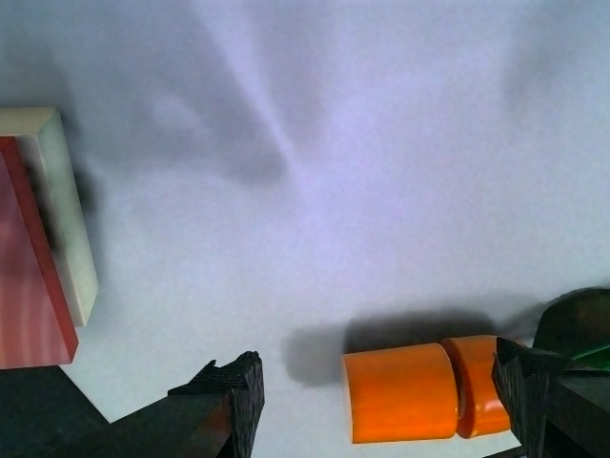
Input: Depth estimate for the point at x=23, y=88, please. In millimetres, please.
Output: 169 mm
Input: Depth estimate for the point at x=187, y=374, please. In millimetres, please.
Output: 240 mm
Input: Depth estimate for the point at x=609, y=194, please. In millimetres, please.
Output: 213 mm
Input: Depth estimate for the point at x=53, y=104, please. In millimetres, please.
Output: 173 mm
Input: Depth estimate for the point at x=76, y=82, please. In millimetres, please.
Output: 170 mm
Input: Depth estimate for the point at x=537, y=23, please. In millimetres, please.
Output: 175 mm
